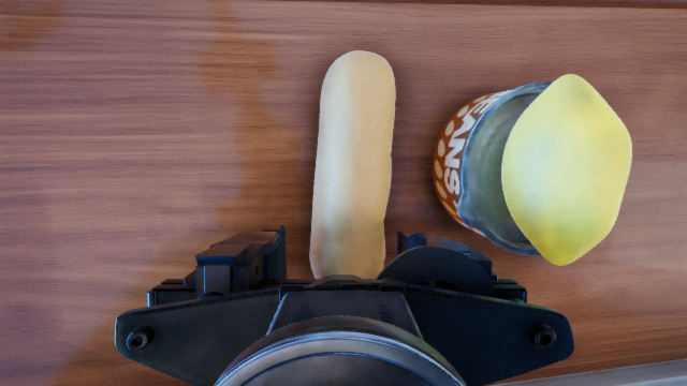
<question>Does point (662, 359) appear on the left or right relative to the tool tip?</question>
<answer>right</answer>
<question>Hey, is point (8, 294) within 0.059 metres of your fingertips right now?</question>
<answer>Nope</answer>
<question>Quick one: lateral offset from the jaws to point (24, 260)? (in metres) No need to be exact.</question>
<answer>0.12 to the left</answer>
<question>What's the approach distance from the fingertips to point (662, 359)? (in metres) No need to be exact. Number only.</question>
<answer>0.06</answer>
<question>In the gripper's camera frame: up or down to point at point (662, 359)?</question>
<answer>down</answer>
<question>Where along the depth axis is point (24, 260), counting from the camera? (in metres) No need to be exact. Number only.</question>
<answer>0.16</answer>
